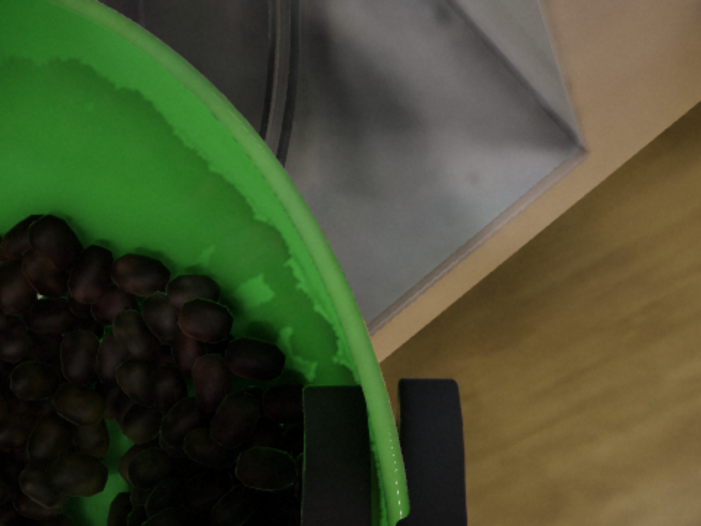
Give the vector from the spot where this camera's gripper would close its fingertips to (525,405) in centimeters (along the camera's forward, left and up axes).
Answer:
(13.0, -4.4, -1.7)

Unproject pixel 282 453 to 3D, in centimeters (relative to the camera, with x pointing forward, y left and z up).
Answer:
(14.6, 1.1, -3.1)

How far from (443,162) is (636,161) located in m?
0.071

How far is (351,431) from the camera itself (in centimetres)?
9.8

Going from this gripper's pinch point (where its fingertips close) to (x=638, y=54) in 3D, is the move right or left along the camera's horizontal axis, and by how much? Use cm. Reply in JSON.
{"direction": "right", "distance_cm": 4.3}

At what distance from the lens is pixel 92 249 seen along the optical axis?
16.9 cm

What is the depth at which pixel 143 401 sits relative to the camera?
162mm

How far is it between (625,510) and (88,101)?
0.564 feet

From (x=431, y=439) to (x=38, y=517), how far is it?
0.103 metres

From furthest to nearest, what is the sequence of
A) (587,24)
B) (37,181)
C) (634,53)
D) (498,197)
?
(498,197) → (37,181) → (634,53) → (587,24)

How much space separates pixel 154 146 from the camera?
14.0 cm

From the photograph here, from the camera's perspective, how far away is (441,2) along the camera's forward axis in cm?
19.6

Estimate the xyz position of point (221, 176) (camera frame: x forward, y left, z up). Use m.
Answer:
(0.130, 0.019, 0.013)

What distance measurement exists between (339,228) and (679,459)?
0.109 metres

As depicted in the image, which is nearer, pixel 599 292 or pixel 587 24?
pixel 587 24

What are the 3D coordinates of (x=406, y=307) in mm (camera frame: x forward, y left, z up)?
(193, -12, -10)

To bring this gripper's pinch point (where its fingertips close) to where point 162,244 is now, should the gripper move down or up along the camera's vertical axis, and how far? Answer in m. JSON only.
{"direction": "up", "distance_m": 0.025}

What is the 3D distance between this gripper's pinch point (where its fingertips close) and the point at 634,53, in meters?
0.076

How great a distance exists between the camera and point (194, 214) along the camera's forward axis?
151 millimetres

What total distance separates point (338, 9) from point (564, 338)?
0.105m

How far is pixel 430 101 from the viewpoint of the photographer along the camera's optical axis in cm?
19.5

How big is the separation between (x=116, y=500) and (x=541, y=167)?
0.108 m

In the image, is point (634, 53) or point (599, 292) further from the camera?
point (599, 292)

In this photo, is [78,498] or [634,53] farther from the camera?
[78,498]

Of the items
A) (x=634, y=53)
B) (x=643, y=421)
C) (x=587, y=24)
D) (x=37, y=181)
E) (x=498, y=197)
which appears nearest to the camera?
(x=587, y=24)

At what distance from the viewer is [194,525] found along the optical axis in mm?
158

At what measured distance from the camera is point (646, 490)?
231 mm
